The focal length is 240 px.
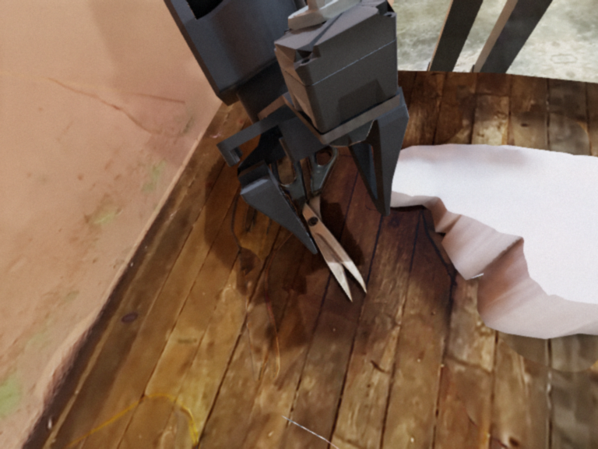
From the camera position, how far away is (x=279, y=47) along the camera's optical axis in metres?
0.062

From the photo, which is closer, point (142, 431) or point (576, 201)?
point (576, 201)

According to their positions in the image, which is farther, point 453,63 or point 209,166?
point 453,63

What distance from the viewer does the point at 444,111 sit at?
0.285 m

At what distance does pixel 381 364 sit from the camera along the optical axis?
201mm

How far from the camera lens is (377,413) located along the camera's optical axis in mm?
189

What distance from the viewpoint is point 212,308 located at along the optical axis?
245mm

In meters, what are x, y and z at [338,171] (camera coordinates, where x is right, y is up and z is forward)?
(0.046, 0.062, 0.279)

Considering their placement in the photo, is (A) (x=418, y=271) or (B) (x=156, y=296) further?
(B) (x=156, y=296)

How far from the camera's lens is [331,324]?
0.719 ft

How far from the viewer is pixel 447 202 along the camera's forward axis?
22.2 centimetres

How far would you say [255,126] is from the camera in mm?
122

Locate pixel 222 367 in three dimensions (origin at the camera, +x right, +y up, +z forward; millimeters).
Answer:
(-72, -134, 222)

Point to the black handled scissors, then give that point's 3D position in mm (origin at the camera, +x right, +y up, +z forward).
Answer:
(336, 253), at (38, -29, 235)

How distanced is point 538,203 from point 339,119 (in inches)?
8.64

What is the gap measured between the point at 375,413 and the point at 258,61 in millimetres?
254

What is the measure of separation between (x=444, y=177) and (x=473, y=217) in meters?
0.050

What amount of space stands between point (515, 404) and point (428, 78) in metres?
0.350
